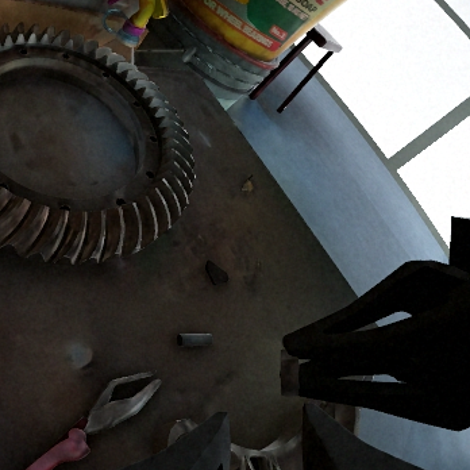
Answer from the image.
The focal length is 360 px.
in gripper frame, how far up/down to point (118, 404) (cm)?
The up/down offset of point (118, 404) from the tool axis, in the gripper frame, is 7.8 cm down.
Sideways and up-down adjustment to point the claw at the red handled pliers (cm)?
The alignment correction needed for the red handled pliers in the end effector's frame is 11.7 cm left and 8.7 cm down.
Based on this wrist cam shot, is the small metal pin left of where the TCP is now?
Yes.
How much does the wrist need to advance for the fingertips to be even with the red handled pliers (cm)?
Only counting the approach direction, the red handled pliers are forward of the fingertip plane by 6.2 cm.
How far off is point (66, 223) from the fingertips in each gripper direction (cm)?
I can touch point (66, 223) with my fingertips by moving 14.2 cm left, 3.9 cm up and 13.9 cm forward.
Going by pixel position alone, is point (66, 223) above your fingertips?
Yes.
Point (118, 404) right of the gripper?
No.
